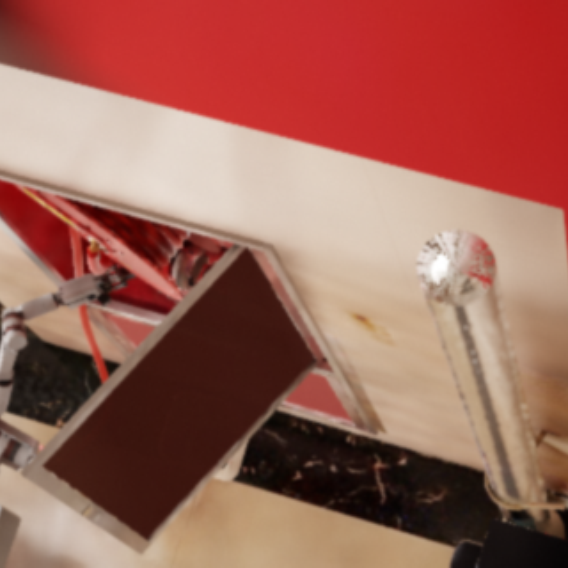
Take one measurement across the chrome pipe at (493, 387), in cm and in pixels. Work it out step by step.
Real size ≈ 11.6 cm
Opposite edges: (460, 397), (521, 379)
Apparent size = √((521 - 460)² + (397 - 379)²) = 64 px
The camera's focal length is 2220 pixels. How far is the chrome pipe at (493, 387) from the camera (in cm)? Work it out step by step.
Depth = focal length · real size / apparent size = 2220 · 11.6 / 64 = 402.4 cm
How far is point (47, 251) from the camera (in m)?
5.064
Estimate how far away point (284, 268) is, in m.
4.266
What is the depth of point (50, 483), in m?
4.278
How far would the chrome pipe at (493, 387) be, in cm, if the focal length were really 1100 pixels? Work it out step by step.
Depth = focal length · real size / apparent size = 1100 · 11.6 / 64 = 199.4 cm
